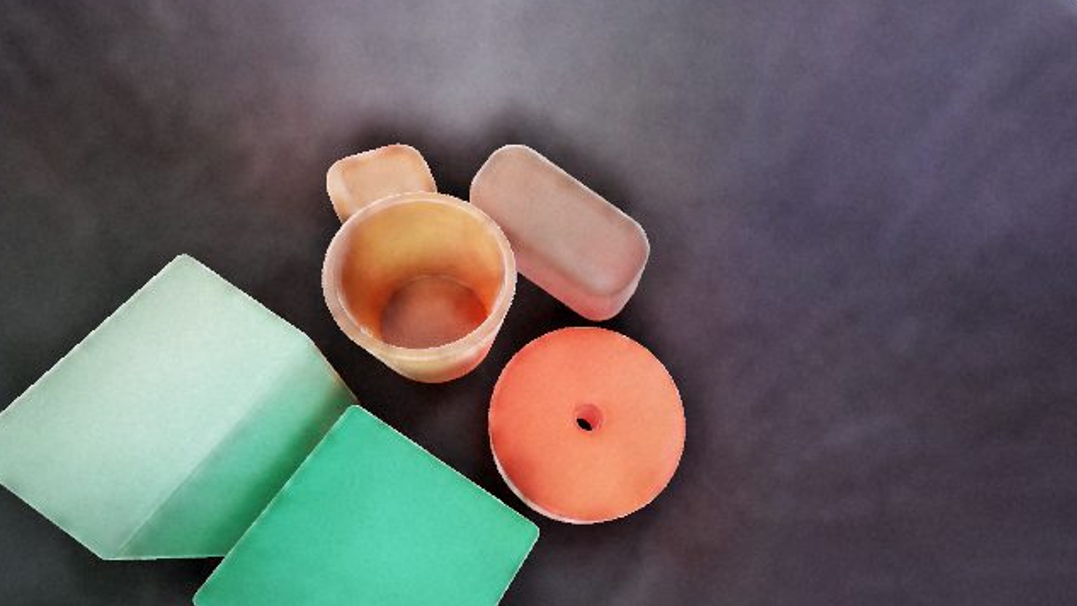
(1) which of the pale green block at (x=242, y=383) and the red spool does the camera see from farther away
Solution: the red spool
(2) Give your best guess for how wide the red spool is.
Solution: 3.4 cm
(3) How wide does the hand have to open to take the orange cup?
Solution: 3.9 cm
